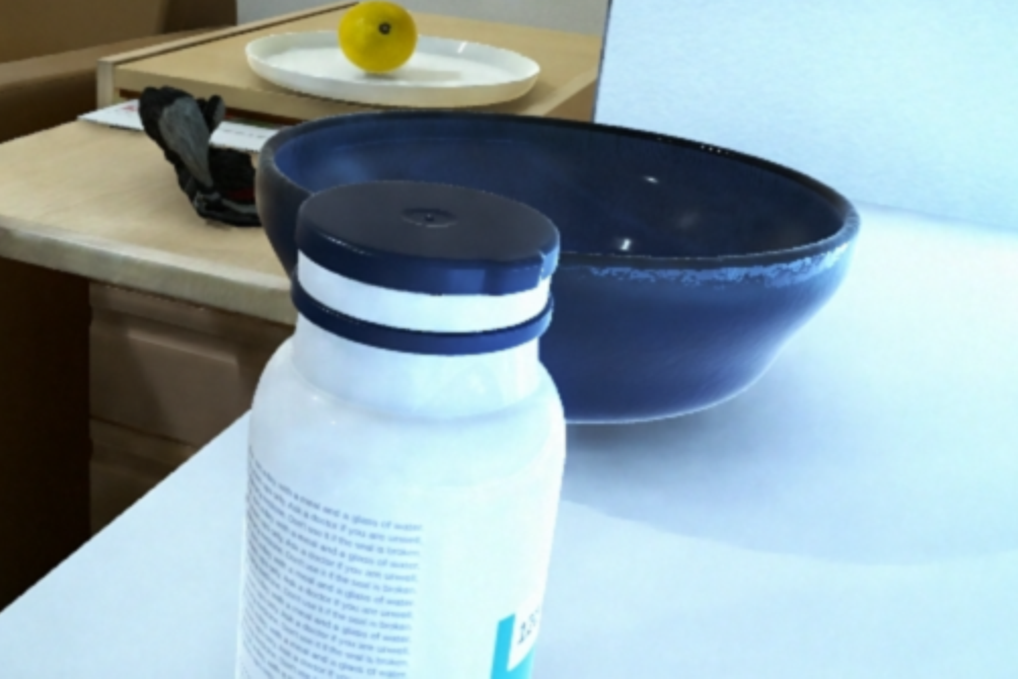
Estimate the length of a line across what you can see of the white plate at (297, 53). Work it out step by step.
Real span ≈ 26.0 cm
Opposite edges: (249, 62), (537, 77)
Span in pixels = √((537 - 249)² + (77 - 62)²) = 288 px
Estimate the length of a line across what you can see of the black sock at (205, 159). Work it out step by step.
Real span ≈ 10.0 cm
Opposite edges: (169, 87), (239, 226)
Span in pixels = √((239 - 169)² + (226 - 87)²) = 156 px
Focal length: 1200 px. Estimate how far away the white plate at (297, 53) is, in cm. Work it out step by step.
Depth = focal length × real span / span in pixels = 1200 × 26.0 / 288 = 108.3 cm
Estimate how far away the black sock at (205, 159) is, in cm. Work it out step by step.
Depth = focal length × real span / span in pixels = 1200 × 10.0 / 156 = 76.9 cm
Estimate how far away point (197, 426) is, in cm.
111.4
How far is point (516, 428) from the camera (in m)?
0.17
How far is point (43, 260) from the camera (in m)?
0.73
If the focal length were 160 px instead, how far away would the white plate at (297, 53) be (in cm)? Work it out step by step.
Depth = focal length × real span / span in pixels = 160 × 26.0 / 288 = 14.4 cm
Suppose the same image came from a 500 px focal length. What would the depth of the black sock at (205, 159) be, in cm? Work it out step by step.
Depth = focal length × real span / span in pixels = 500 × 10.0 / 156 = 32.1 cm
